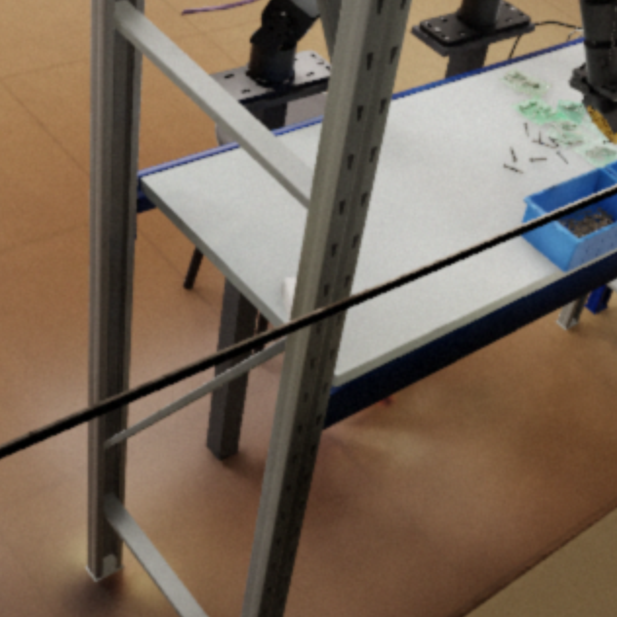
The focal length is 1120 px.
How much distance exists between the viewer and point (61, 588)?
6.187 ft

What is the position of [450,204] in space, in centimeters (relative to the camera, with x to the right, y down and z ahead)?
(18.3, -13.5, 144.0)

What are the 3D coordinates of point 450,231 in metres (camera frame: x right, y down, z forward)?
(0.178, -0.097, 1.398)

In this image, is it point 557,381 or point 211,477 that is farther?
point 557,381

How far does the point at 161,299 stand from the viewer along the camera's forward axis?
2403 mm

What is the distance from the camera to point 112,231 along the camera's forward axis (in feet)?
4.76

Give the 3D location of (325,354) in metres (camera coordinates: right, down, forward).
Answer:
(0.017, 0.046, 1.135)

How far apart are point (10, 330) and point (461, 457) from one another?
920mm

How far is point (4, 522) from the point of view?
1965 millimetres

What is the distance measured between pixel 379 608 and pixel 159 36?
1118 millimetres

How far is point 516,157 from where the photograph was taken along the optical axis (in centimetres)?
154.0

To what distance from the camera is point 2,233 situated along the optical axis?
98.12 inches

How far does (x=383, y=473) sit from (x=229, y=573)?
361 mm

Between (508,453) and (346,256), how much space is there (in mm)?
1258

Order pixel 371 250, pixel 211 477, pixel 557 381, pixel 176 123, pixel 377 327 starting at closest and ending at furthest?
pixel 377 327 < pixel 371 250 < pixel 211 477 < pixel 557 381 < pixel 176 123

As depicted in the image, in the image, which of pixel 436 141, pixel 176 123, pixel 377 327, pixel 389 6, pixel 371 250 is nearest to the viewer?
pixel 389 6

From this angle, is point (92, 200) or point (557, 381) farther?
point (557, 381)

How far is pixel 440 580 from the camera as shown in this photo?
1974mm

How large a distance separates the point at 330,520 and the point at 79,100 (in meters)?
1.39

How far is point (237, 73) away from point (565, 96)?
1.654 ft

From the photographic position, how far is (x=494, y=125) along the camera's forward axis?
62.66 inches

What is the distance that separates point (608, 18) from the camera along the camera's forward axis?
1296mm

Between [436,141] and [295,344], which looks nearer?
[295,344]
